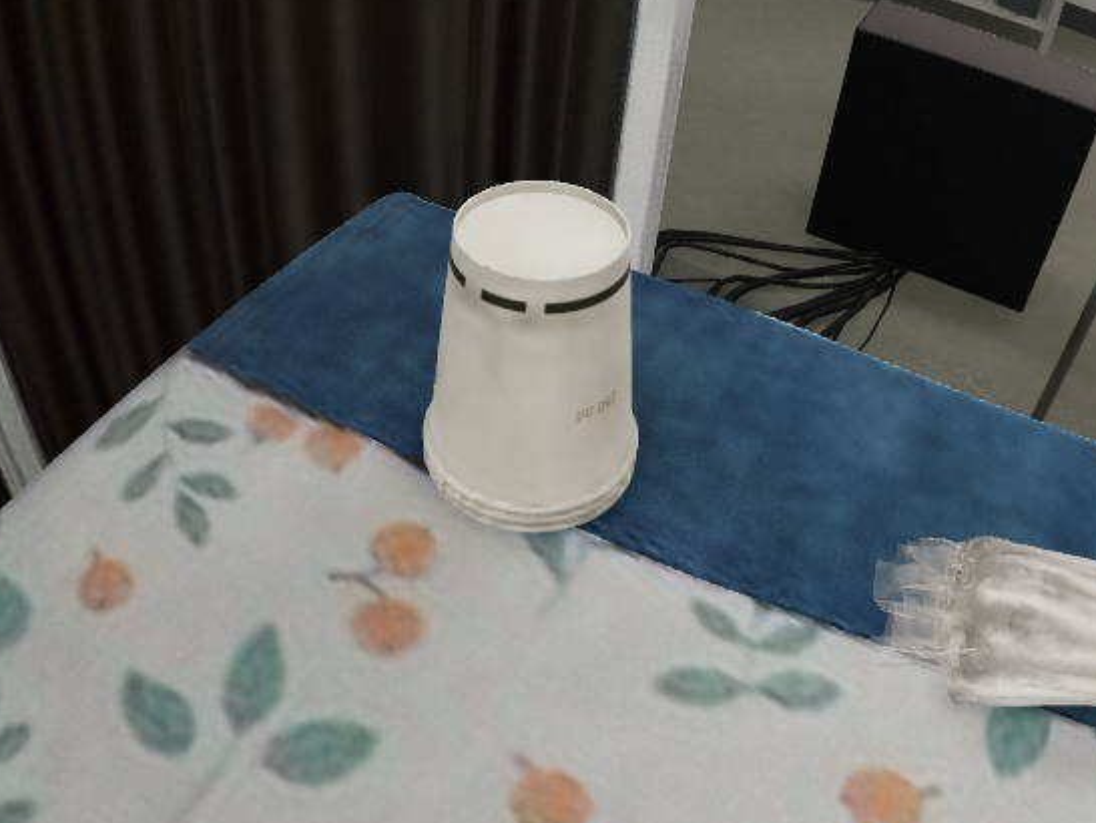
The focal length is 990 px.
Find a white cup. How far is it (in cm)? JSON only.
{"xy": [559, 380], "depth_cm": 29.1}
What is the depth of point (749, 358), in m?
0.407
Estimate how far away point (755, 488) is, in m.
0.355
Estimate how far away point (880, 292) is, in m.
1.677
